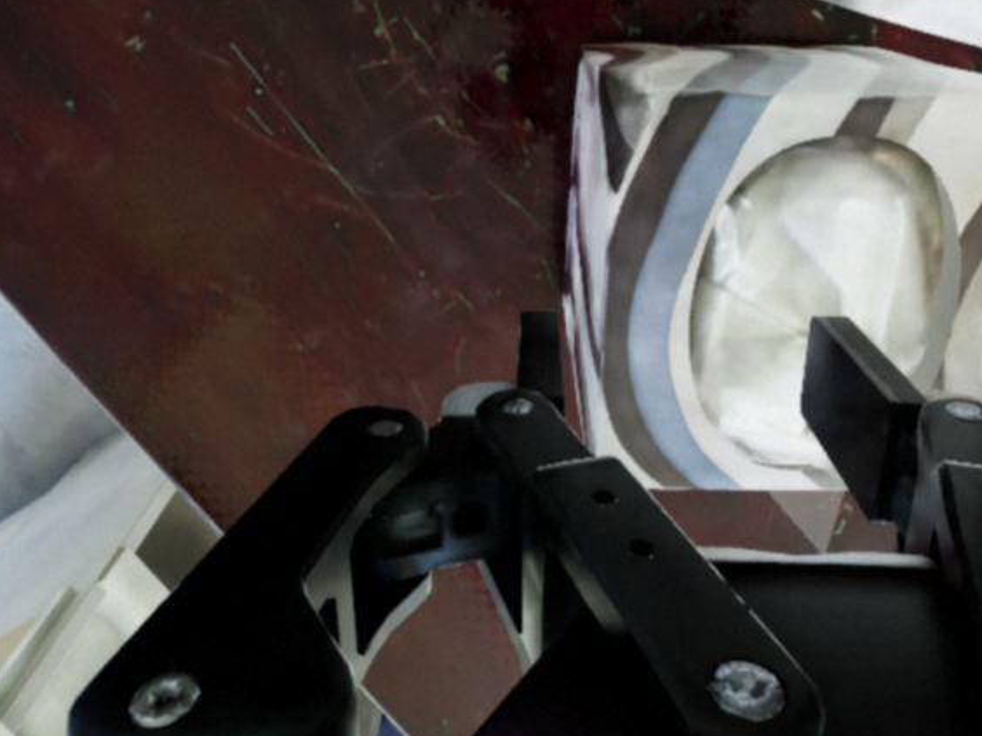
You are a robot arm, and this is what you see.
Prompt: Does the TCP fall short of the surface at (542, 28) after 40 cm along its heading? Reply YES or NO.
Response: NO

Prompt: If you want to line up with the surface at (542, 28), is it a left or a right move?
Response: Left

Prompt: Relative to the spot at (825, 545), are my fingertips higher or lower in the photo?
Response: Higher

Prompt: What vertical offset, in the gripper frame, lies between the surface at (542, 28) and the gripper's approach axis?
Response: 5.2 cm up

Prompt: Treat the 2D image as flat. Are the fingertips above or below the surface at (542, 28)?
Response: Below

